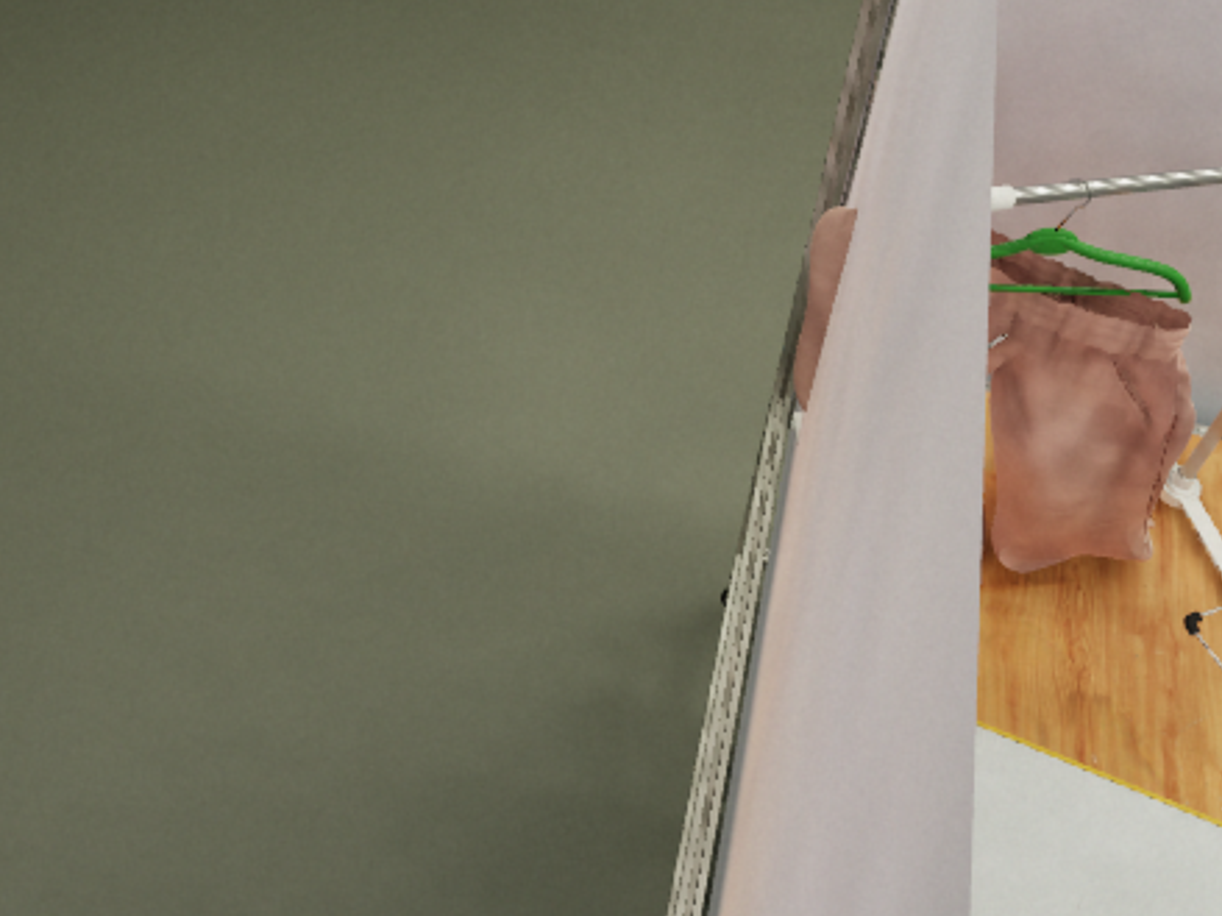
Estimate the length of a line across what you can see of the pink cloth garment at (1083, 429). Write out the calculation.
Physical size ≈ 22.2 cm
Endpoints: (991, 433), (1193, 426)
Apparent size = √((1193 - 991)² + (433 - 426)²) = 202 px
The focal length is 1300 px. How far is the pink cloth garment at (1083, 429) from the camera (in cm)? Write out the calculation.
Distance from the camera = focal length × physical size / apparent size = 1300 × 22.2 / 202 = 142.9 cm
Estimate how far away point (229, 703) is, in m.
2.151
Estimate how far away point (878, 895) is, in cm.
47.7
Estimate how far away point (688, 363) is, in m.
2.776
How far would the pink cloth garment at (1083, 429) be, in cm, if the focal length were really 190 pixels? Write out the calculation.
Distance from the camera = focal length × physical size / apparent size = 190 × 22.2 / 202 = 20.9 cm
